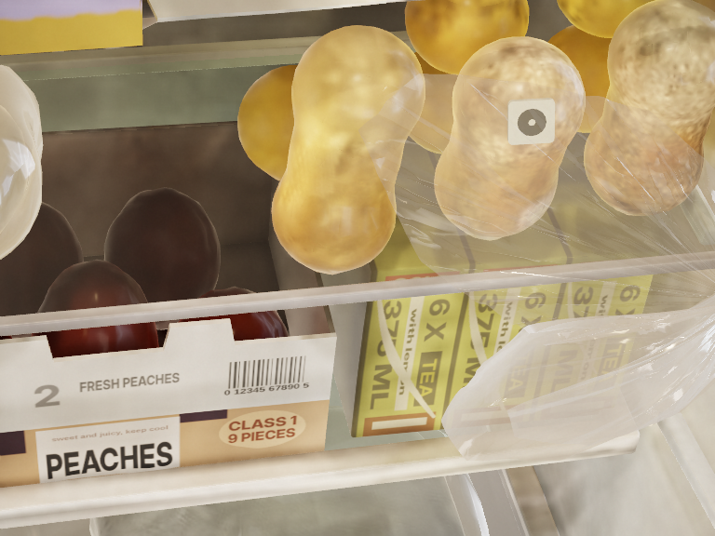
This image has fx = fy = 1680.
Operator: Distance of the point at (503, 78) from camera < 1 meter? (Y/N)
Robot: Y
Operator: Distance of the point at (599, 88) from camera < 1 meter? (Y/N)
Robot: Y
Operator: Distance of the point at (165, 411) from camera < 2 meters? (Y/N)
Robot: Y
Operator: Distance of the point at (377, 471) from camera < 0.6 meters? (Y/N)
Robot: N
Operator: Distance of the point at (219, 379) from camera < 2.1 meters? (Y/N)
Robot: Y
